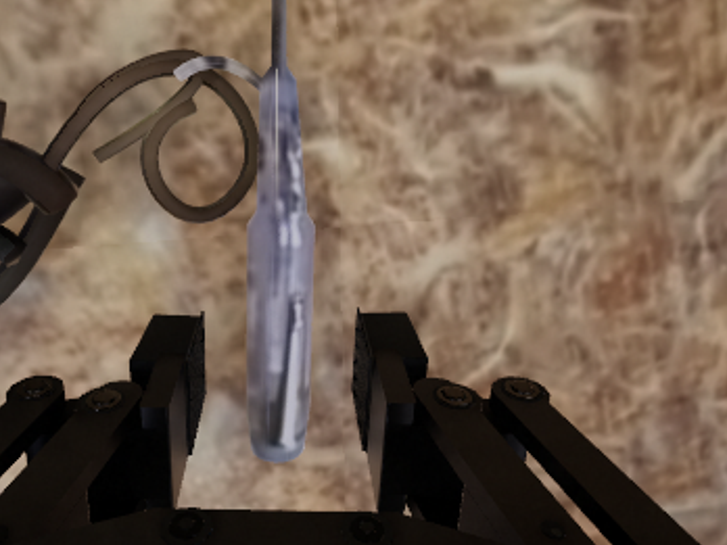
Prompt: hey which is further back, the translucent screwdriver located at 280,422 or point 381,412
Use a full sentence.
Response: For the translucent screwdriver located at 280,422 versus point 381,412, the deeper object is the translucent screwdriver located at 280,422.

Prompt: What's the distance from my viewpoint to point 611,470? Roughly is fine. Tell me briefly.
Response: Point 611,470 lies at roughly 3 in from the camera.

Prompt: what depth is point 132,408 at
Roughly is fine. Tell me briefly.
Response: Point 132,408 appears at a camera distance of 3 in.

Prompt: distance camera point 149,138
Roughly is fine. Tell me briefly.
Response: Point 149,138 sits 4 in from the camera.

Prompt: How much distance separates the camera from point 88,466? Roughly is fine. Use a full sentence.
Response: Seen from the camera, point 88,466 lies at a depth of 3 in.

Prompt: What is the depth value of point 416,495? Roughly is fine. Tell me briefly.
Response: The distance between the lens and point 416,495 is 4 in.

